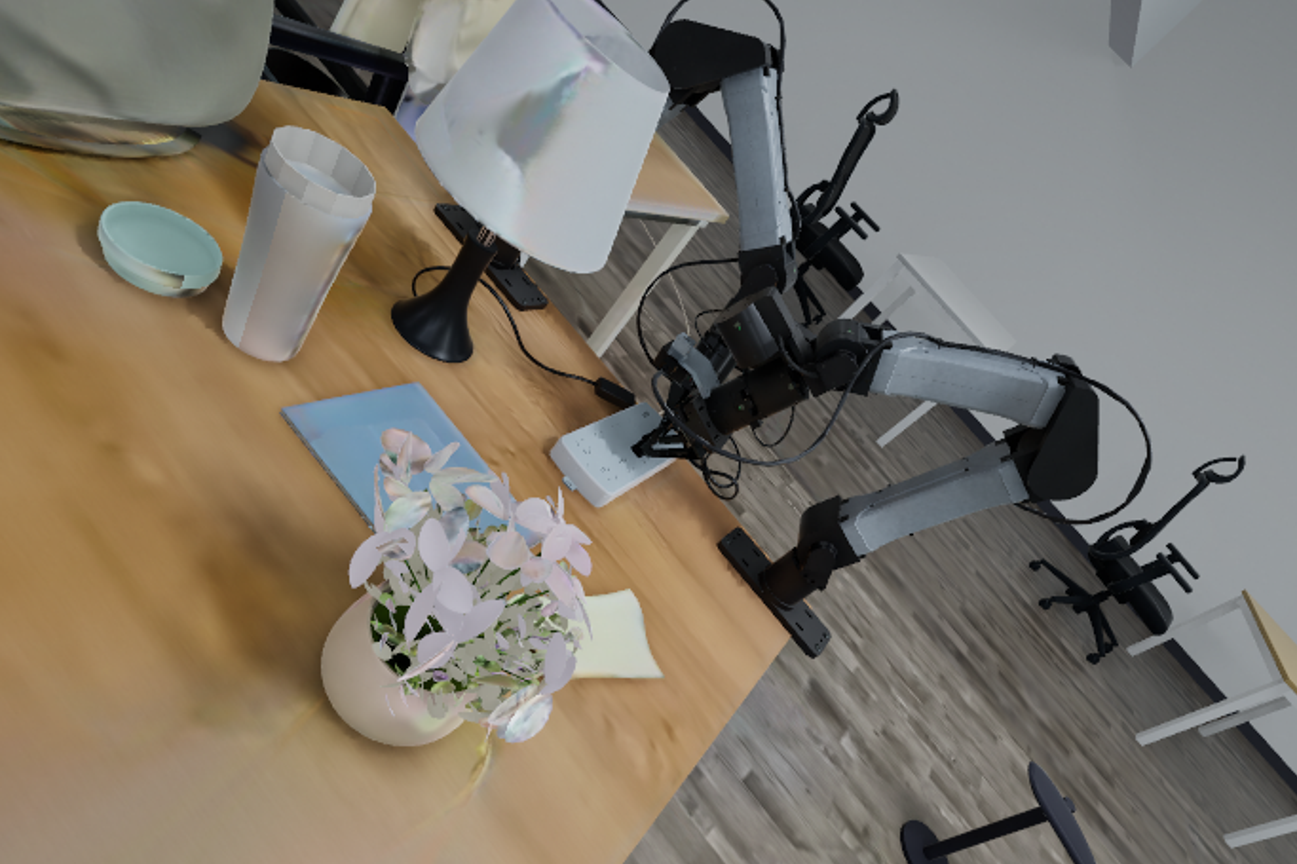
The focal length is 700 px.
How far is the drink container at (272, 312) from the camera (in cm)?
60.8
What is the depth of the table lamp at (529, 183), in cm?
63.3
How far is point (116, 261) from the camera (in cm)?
59.7
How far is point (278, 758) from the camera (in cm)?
46.8
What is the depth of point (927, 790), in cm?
230.9
